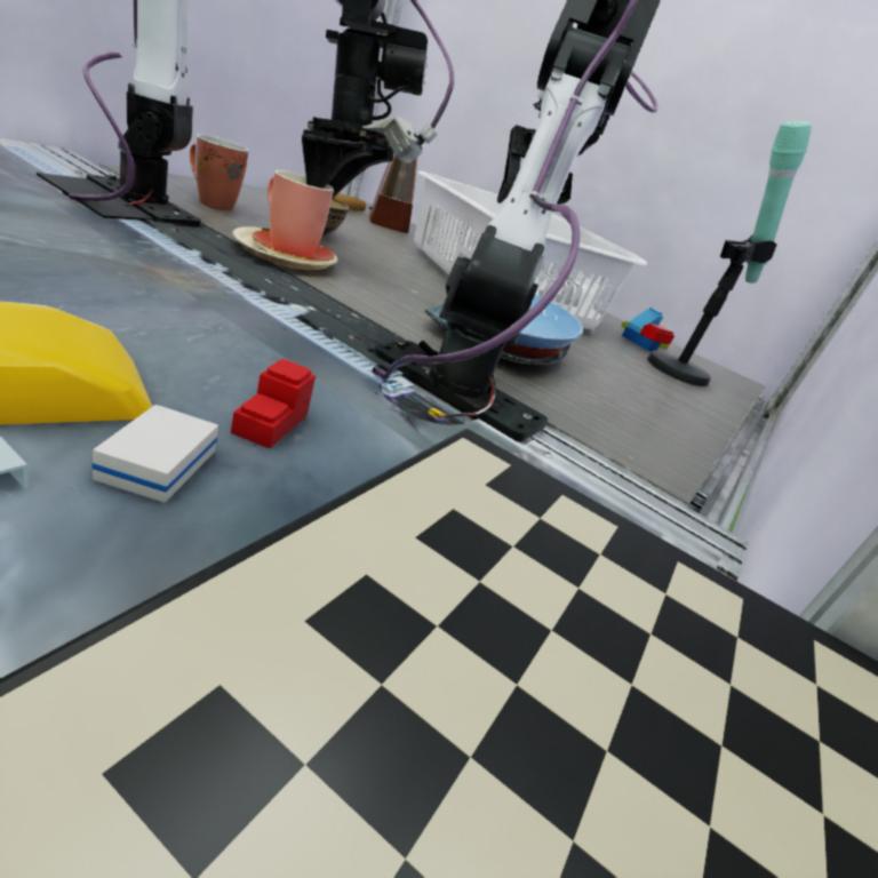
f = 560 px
Tip to tip, the red step-shaped block at column 269, row 422 measures about 2.8 inches.
The estimated width of the red step-shaped block at column 269, row 422 is 1.6 inches.
The white box at column 153, row 454 and the red step-shaped block at column 269, row 422 sit about 3.5 inches from each other.
The estimated depth of the black microphone stand at column 683, row 369 from the camera is 36.9 inches.
The segment joining the black microphone stand at column 683, row 369 and the mint green microphone at column 783, row 174 has a length of 12.2 inches.
